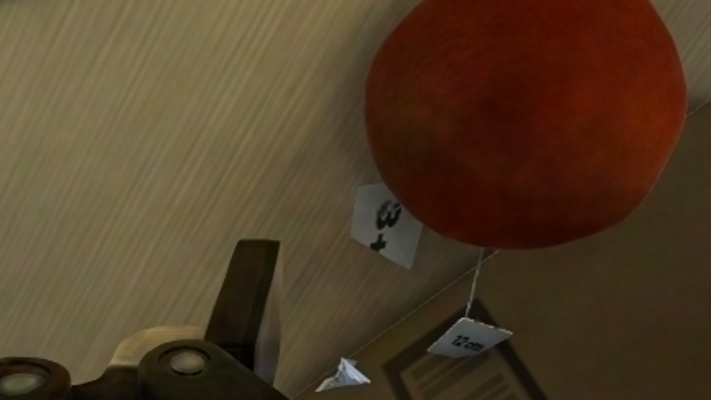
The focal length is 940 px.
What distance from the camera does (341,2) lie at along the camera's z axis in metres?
0.251

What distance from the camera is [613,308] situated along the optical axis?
25.9cm

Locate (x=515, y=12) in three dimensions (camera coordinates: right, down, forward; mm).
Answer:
(36, -42, 209)

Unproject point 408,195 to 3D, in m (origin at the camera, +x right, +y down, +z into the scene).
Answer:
(0.013, -0.001, 0.233)

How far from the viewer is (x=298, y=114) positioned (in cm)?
26.3

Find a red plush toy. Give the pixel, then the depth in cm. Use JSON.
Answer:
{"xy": [542, 116], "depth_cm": 20.5}

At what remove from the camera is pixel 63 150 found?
249mm

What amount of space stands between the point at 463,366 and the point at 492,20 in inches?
4.32

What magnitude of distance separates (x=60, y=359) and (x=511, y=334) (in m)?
0.133

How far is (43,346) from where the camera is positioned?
0.276 meters

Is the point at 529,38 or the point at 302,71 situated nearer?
the point at 529,38

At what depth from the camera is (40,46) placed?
0.235 meters

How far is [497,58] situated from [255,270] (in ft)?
0.299

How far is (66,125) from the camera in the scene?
247 mm

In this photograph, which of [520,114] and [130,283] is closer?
[520,114]

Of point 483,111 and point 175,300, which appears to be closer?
point 483,111

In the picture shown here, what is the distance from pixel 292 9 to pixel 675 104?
0.100 meters

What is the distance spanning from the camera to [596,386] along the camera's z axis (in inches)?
9.63
